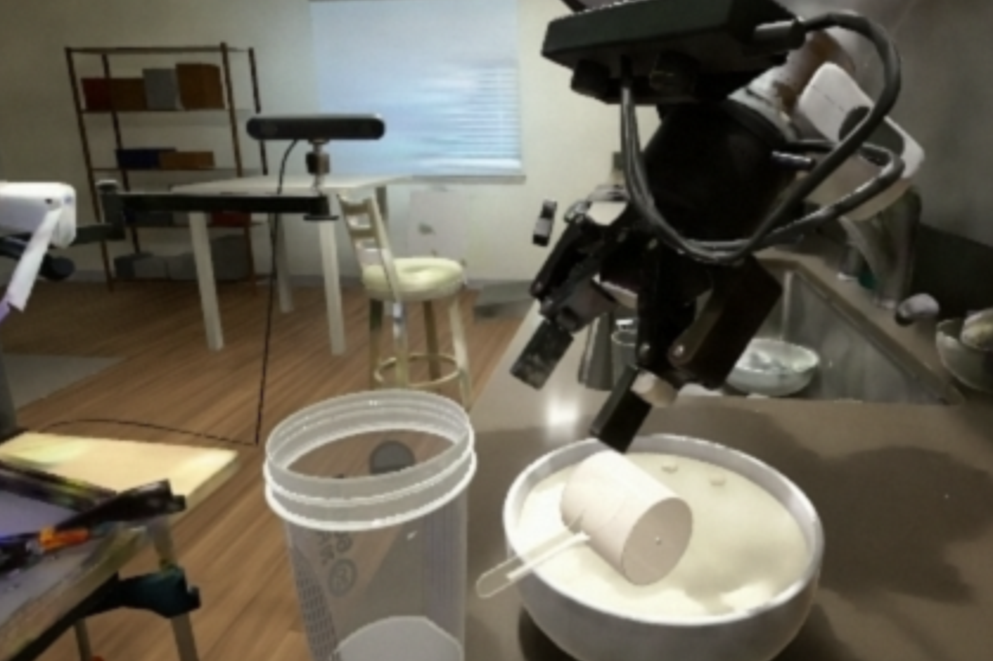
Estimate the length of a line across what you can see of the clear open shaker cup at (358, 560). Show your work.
True span ≈ 7.7 cm
Edge pixels: (289, 560), (466, 560)
Apparent span = 466 - 289 = 177 px
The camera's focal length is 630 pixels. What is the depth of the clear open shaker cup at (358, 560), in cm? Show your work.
Depth = focal length · true span / apparent span = 630 · 7.7 / 177 = 27.4 cm
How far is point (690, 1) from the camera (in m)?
0.243
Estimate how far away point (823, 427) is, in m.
0.569
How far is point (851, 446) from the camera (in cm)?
53.5
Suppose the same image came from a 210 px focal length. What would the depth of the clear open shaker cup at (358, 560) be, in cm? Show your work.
Depth = focal length · true span / apparent span = 210 · 7.7 / 177 = 9.1 cm
